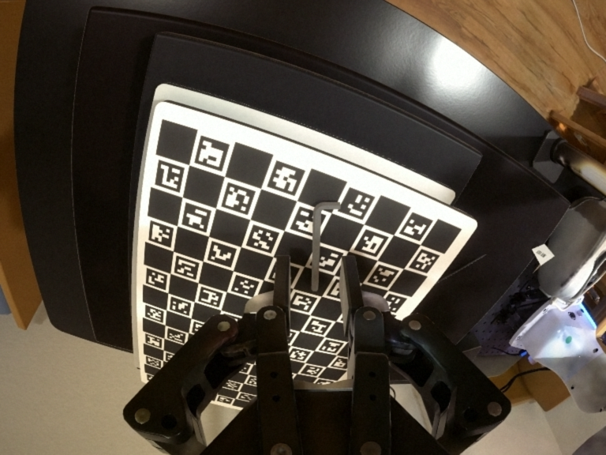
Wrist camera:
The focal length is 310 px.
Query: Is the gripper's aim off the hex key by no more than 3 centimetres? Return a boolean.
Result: True
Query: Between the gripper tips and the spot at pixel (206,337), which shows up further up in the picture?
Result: The gripper tips
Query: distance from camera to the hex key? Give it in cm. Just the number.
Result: 18.3
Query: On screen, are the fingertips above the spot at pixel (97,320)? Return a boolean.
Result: True
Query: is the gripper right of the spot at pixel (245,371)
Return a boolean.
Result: True
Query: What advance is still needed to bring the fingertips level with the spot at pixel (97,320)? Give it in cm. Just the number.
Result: 5.3
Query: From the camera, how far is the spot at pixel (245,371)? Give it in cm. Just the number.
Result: 25.1
